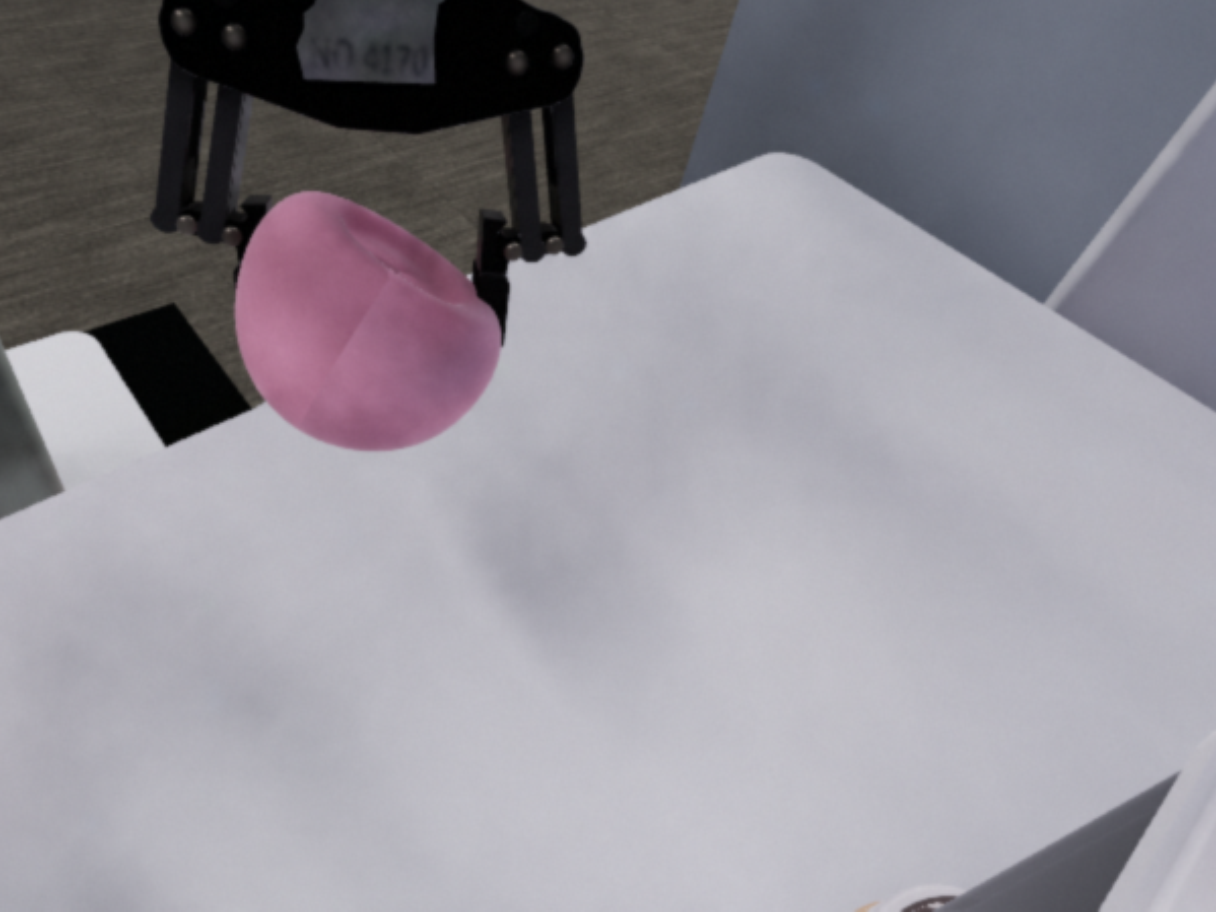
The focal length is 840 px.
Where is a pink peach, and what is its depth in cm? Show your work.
Location: (323, 287)
Opposite edges: (243, 257), (470, 409)
Size in pixels = sqrt((470 - 243)^2 + (409 - 257)^2) = 273 px
Physical size: about 6.0 cm
Distance from the camera = focal length * physical size / size in pixels = 840 * 6.0 / 273 = 18.5 cm
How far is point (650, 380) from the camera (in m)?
0.413
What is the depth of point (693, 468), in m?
0.379
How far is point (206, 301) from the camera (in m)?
1.470
